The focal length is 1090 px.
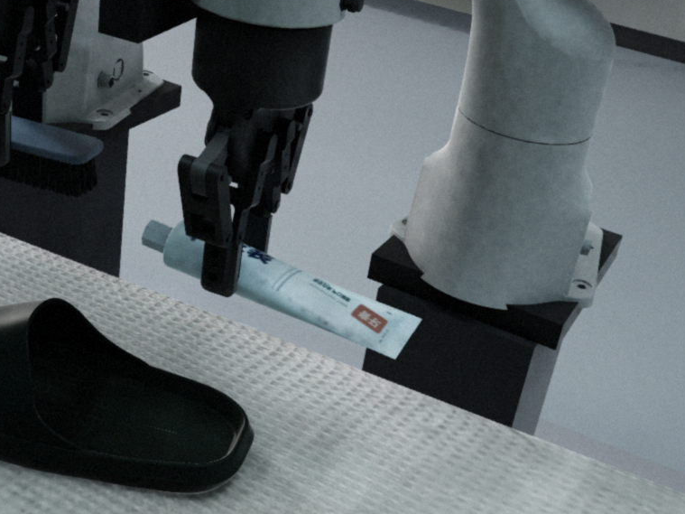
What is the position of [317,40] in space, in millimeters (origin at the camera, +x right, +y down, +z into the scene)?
(-14, -116, 583)

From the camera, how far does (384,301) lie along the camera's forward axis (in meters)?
0.924

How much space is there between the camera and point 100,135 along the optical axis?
42.81 inches

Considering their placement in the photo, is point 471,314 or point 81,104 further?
point 81,104

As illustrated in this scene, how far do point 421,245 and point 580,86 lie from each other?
0.622 feet

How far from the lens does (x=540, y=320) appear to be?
87.5 cm

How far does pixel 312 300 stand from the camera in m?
0.649

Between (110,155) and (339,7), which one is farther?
(110,155)

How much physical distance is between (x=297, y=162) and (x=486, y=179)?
0.218m

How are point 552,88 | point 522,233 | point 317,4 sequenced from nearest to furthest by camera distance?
point 317,4, point 552,88, point 522,233

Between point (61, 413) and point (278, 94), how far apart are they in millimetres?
262

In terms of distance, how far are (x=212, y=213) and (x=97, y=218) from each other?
599 mm

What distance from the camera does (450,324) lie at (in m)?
0.903

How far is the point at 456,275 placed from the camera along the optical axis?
34.92 inches

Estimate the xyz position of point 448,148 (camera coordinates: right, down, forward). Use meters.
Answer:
(0.087, -0.089, 0.895)

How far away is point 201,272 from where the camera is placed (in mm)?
656

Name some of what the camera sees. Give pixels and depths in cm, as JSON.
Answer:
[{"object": "black slipper", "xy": [199, 435], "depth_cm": 69.1}, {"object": "white toothpaste tube", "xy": [388, 336], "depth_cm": 64.5}, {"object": "blue-grey brush", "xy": [35, 165], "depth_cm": 70.6}]

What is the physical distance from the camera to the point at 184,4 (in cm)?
62.1
